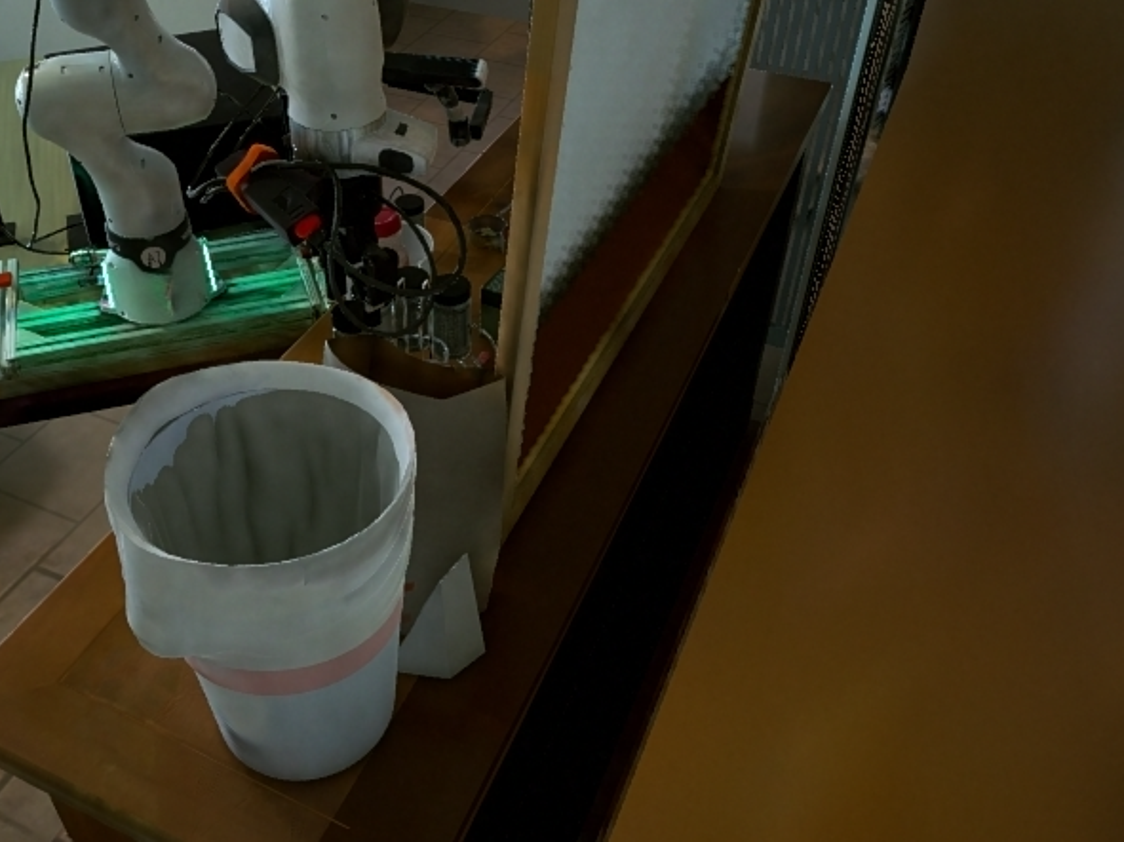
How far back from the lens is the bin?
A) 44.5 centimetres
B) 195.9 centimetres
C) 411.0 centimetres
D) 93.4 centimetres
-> D
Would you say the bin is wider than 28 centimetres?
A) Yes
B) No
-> B
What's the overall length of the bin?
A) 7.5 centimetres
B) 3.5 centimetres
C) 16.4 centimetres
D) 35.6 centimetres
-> D
